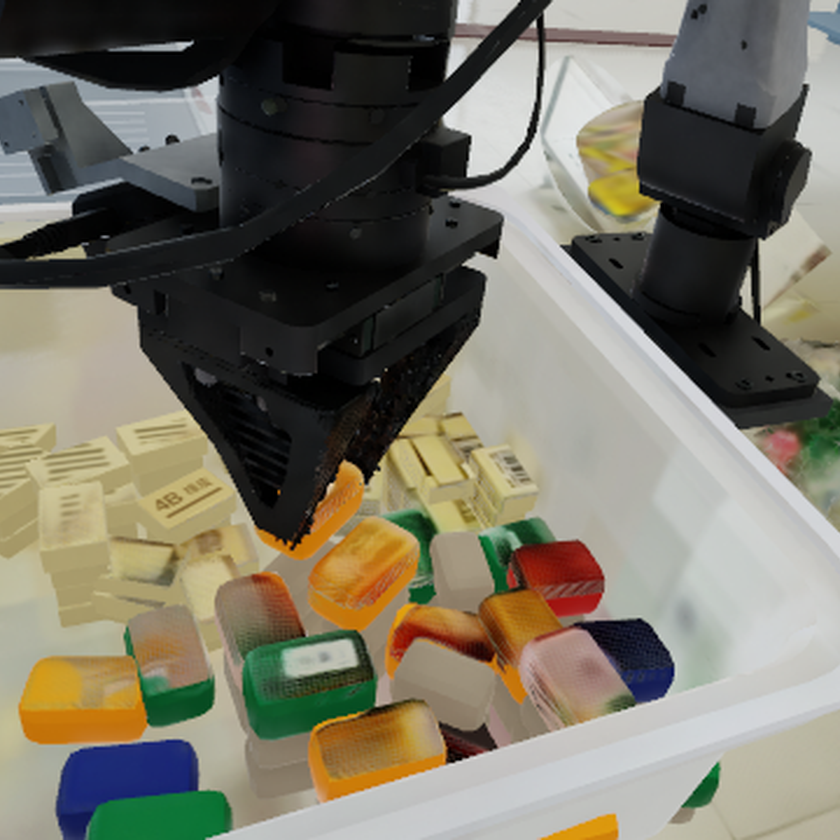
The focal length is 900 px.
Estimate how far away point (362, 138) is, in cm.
21.3
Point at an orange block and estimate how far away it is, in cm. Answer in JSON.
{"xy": [346, 568], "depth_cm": 28.8}
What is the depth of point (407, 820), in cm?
16.9
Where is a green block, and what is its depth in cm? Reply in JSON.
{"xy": [278, 687], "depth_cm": 25.4}
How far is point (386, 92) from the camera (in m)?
0.21
